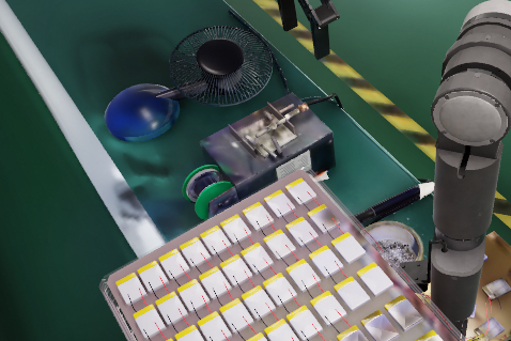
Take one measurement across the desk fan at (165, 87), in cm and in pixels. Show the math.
Real size: about 28.6 cm
Endpoints: (104, 112), (267, 47)
Apparent size = sqrt((267 - 104)^2 + (112 - 47)^2) = 175 px
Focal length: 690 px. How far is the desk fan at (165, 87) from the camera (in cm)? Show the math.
Distance = focal length * real size / apparent size = 690 * 28.6 / 175 = 112.8 cm
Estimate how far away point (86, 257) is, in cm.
98.6
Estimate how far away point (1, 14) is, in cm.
136.8
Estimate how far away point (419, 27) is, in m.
2.358
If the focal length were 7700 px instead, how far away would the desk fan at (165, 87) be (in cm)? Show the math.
Distance = focal length * real size / apparent size = 7700 * 28.6 / 175 = 1258.4 cm
